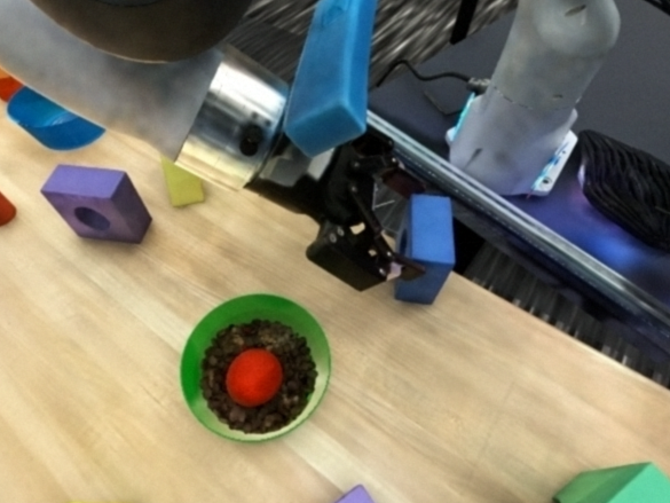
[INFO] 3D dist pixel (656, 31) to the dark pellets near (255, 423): 46.6 inches
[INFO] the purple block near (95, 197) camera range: 13.7 inches
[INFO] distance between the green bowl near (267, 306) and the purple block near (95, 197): 7.8 inches
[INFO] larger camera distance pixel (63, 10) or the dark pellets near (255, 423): the dark pellets near (255, 423)
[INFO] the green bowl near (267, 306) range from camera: 13.4 inches
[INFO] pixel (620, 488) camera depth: 9.7 inches
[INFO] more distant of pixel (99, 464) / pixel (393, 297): pixel (393, 297)
